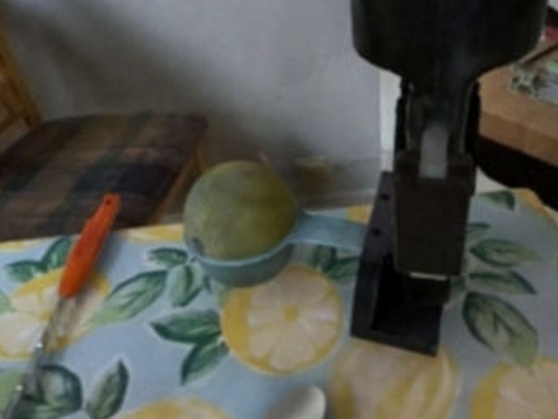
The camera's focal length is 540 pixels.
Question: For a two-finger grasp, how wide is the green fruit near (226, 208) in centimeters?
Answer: 6.4 cm

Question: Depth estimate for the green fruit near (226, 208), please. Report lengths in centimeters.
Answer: 28.9 cm

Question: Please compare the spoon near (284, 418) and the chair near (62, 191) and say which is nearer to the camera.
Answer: The spoon

